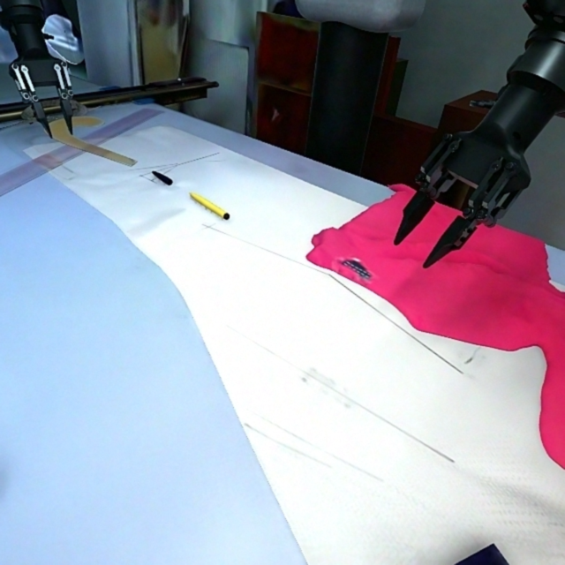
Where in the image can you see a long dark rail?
(185, 94)

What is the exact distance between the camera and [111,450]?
0.32m

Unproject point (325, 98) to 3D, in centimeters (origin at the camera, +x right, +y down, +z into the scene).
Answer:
(8.3, -35.7, 81.5)

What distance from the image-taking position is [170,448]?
327mm

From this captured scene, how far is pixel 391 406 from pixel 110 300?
1.017ft

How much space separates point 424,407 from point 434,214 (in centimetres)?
39.3

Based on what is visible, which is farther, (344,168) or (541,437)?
(344,168)

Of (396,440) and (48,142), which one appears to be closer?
(396,440)

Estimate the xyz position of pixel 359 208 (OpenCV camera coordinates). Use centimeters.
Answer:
(12.6, -12.0, 68.7)

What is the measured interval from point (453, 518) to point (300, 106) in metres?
1.23

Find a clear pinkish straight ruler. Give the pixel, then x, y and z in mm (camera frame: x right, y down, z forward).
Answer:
(43, 161), at (-413, -210, 727)

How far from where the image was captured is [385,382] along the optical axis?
39.6cm

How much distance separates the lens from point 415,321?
46.7 cm

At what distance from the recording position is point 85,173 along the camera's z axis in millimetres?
706

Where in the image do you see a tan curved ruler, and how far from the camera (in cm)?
[61, 131], 77.9 cm

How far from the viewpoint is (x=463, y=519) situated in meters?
0.30

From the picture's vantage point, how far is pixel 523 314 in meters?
0.49

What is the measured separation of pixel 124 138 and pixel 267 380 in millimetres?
673

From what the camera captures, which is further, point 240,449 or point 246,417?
point 246,417

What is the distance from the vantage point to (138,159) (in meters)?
0.77
